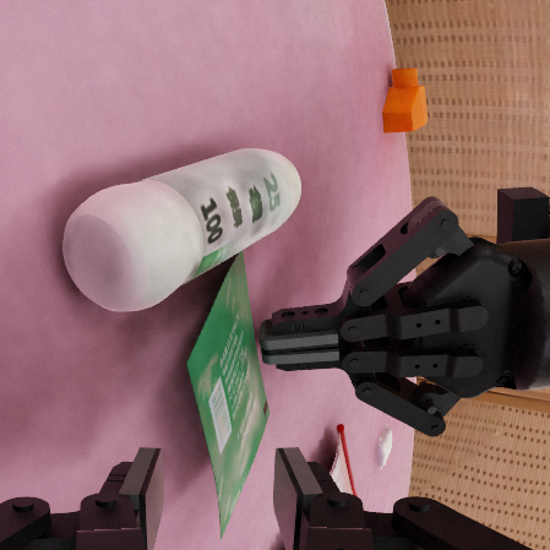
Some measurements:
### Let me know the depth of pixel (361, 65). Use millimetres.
roughly 372 mm

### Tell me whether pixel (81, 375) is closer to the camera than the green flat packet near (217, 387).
yes

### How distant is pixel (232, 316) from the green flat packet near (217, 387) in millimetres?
roughly 35 mm

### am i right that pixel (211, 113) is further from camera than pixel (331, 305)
no

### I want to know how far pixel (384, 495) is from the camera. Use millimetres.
roughly 673 mm

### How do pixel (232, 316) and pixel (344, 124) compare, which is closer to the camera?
pixel (232, 316)

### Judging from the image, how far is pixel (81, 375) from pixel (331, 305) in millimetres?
roughly 129 mm

